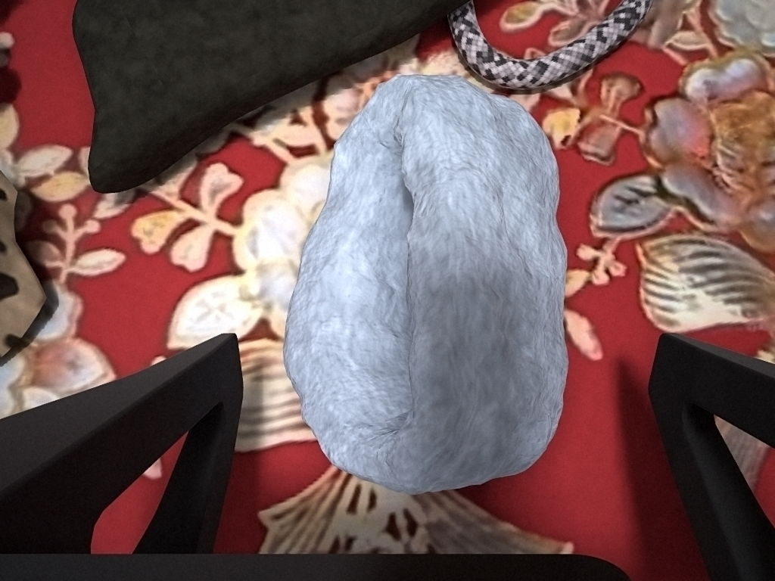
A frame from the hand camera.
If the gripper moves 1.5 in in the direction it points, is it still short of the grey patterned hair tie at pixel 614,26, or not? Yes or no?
yes
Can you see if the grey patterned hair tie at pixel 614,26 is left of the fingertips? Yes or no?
no
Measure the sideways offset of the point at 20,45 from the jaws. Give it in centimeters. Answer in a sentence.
With respect to the gripper tips, the lateral displacement of the point at 20,45 is 10.9 cm to the left.
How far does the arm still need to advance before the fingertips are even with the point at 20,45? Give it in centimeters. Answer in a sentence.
The approach-axis offset between the TCP and the point at 20,45 is 7.7 cm.
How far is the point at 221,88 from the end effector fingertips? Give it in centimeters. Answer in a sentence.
From the end effector fingertips to the point at 221,88 it is 8.0 cm.
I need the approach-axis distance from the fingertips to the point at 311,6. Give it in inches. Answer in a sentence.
Counting only the direction the gripper points, the point at 311,6 is ahead of the jaw tips by 2.3 in.
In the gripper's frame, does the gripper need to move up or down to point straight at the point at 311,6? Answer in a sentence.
In the gripper's own frame, pointing straight at the point at 311,6 requires the gripper to move up.
